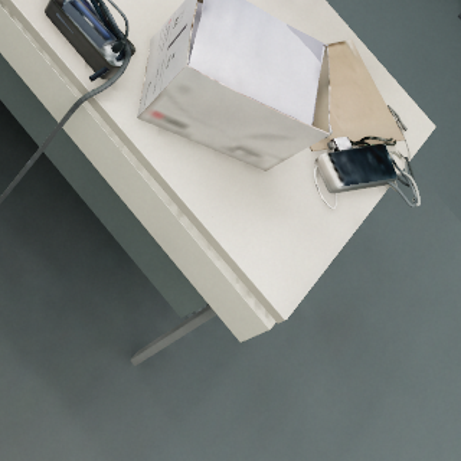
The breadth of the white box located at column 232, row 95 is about 0.4 metres.
